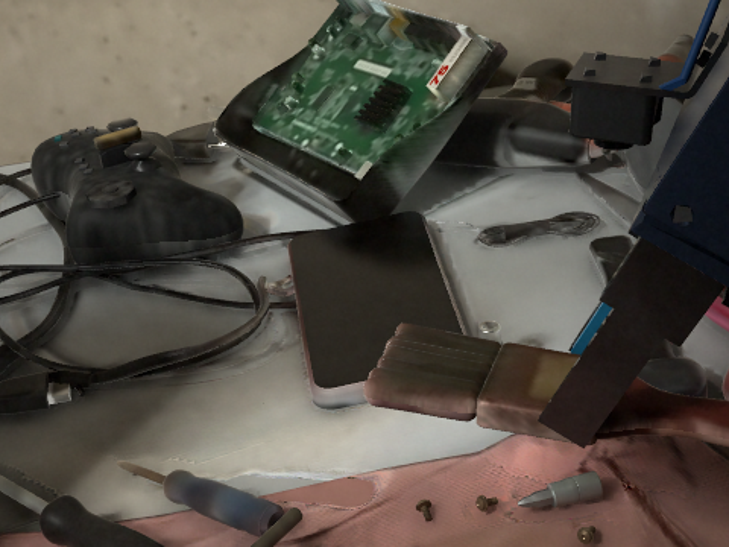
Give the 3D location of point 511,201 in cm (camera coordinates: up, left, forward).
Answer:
(4.2, -8.5, 74.7)

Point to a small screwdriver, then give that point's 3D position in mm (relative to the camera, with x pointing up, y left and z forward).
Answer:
[252, 509], at (-93, 44, 501)

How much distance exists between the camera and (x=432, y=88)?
731 mm

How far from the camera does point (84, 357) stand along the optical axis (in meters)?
0.65

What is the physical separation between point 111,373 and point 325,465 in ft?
0.43

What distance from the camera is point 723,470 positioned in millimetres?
509

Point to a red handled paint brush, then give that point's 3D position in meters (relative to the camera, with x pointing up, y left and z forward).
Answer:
(506, 388), at (-0.038, -0.046, 0.421)

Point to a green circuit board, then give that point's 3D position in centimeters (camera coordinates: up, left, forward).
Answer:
(347, 102), at (10.6, 1.1, 79.8)

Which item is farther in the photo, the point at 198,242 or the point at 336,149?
the point at 336,149

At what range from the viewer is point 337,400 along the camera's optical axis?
0.58m

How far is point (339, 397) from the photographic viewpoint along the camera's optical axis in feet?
1.90

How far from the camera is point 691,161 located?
29.6 centimetres

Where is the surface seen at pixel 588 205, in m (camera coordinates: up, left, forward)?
(0.038, -0.127, 0.730)

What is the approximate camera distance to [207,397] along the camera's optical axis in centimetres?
60.6

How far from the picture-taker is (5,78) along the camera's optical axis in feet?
3.01

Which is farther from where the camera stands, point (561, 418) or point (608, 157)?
point (608, 157)

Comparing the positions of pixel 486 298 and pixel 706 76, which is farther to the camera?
pixel 486 298

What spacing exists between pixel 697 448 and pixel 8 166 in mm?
554

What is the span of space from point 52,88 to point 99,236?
0.855 ft

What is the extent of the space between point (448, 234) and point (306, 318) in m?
0.12
